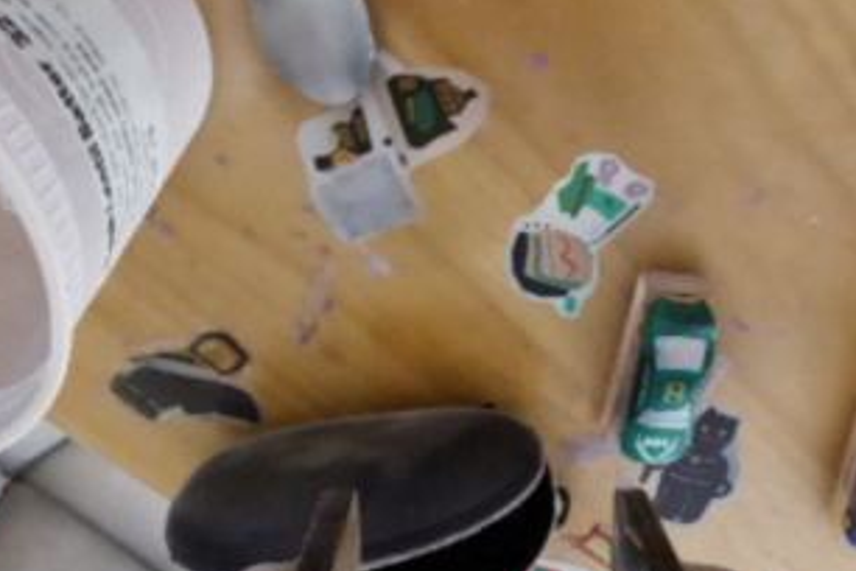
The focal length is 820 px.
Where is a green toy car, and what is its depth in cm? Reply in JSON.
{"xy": [667, 359], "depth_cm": 28.5}
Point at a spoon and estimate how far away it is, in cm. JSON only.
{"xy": [306, 29], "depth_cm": 25.3}
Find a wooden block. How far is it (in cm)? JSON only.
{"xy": [683, 286], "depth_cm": 29.2}
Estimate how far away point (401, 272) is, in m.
0.309
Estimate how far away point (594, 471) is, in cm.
36.2
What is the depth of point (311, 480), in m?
0.296
